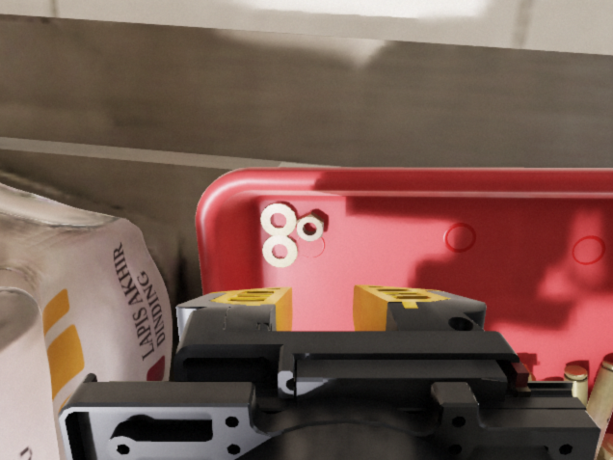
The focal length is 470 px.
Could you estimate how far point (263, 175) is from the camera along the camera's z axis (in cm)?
20.3

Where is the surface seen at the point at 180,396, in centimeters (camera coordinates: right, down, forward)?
(-2.2, 3.0, 8.3)

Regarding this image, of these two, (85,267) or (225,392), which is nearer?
(225,392)

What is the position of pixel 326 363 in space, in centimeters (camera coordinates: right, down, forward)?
(0.4, 2.6, 9.3)

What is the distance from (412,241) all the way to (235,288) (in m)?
0.094

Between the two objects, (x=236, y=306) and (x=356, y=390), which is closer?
(x=356, y=390)

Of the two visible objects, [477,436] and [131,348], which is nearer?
[477,436]

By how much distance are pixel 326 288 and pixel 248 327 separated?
15.6cm

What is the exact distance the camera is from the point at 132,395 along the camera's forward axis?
8.4cm

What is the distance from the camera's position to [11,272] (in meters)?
0.215

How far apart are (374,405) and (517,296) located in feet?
0.613

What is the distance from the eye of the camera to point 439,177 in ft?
0.639

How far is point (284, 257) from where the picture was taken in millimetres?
253

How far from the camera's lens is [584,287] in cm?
24.1

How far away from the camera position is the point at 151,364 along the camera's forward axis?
1.087 feet

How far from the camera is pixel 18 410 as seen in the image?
0.613 feet

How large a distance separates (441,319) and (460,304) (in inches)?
0.41
